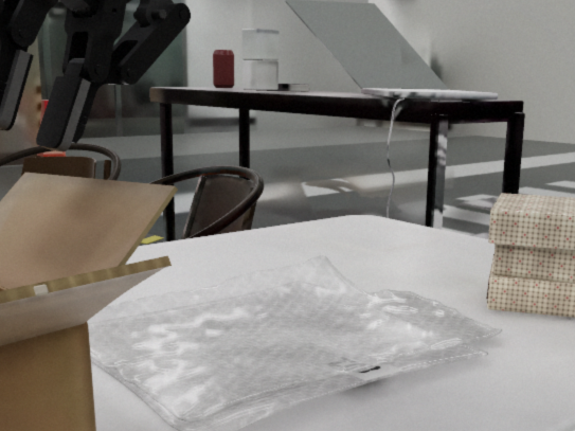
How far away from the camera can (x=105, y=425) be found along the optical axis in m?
0.441

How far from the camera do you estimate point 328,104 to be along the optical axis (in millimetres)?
1816

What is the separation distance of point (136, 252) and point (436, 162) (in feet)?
2.823

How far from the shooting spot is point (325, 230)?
3.305ft

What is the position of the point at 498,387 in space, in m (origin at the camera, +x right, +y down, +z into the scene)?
(0.144, 0.117, 0.494)

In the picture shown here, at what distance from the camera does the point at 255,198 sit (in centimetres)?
180.7

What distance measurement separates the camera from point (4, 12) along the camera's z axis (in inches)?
13.90

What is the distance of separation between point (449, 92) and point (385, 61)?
380 mm

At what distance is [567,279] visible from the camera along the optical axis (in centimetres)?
63.5

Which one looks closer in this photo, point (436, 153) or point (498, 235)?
point (498, 235)

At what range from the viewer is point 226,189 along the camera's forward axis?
2.075 meters

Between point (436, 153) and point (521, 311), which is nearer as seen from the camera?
point (521, 311)

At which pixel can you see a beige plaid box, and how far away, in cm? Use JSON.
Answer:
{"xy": [538, 213], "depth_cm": 63.1}

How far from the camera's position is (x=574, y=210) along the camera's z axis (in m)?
0.644

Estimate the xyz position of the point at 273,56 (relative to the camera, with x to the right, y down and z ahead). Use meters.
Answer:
(-0.038, -0.456, 2.160)

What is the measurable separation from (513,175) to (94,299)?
5.083 feet

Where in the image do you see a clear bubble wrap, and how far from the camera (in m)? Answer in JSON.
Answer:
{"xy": [312, 327], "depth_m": 0.585}

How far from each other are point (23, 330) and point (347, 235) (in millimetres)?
710
